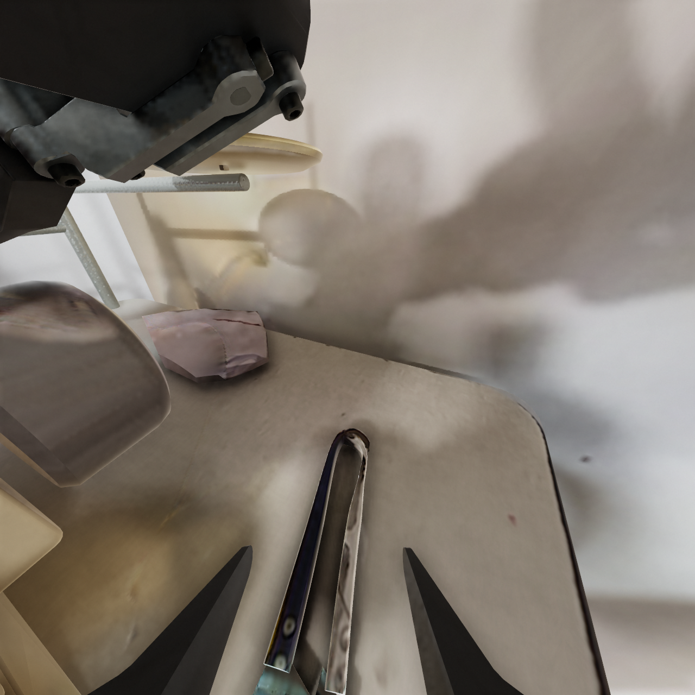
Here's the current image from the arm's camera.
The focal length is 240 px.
Q1. From the point at (192, 18), how far is the point at (497, 72)?
(a) 6.5 inches (b) 30.2 inches (c) 3.0 inches (d) 14.0 inches
A1. (a) 6.5 inches

Q2. Tell me how far it is between the point at (58, 644) and the point at (432, 562).
(a) 1.0 inches (b) 9.7 inches (c) 4.5 inches (d) 2.1 inches
A2. (c) 4.5 inches

Q3. the camera and the point at (432, 562) less than 5 inches apart?
(a) No (b) Yes
A3. (b) Yes

